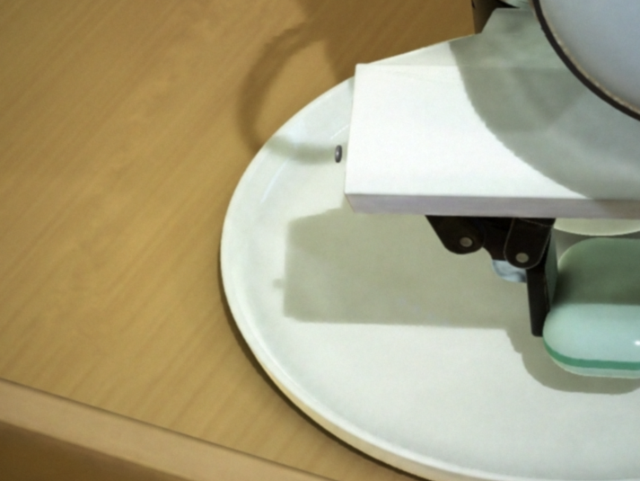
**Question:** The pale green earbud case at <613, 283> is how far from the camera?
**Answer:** Around 86.0 cm.

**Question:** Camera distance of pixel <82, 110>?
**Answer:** Around 105.8 cm.

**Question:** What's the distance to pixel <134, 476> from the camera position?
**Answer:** Around 89.9 cm.

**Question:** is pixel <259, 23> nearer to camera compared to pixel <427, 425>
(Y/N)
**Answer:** N.

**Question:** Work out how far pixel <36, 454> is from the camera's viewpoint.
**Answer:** Around 91.8 cm.

